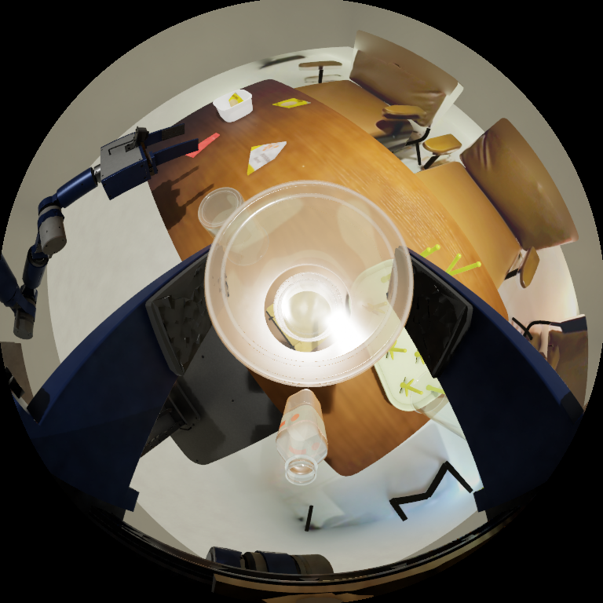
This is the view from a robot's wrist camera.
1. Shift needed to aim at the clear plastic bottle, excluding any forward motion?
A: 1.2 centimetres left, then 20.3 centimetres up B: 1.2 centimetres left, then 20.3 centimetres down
B
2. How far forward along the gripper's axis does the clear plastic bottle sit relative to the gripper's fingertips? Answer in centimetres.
2.7 centimetres
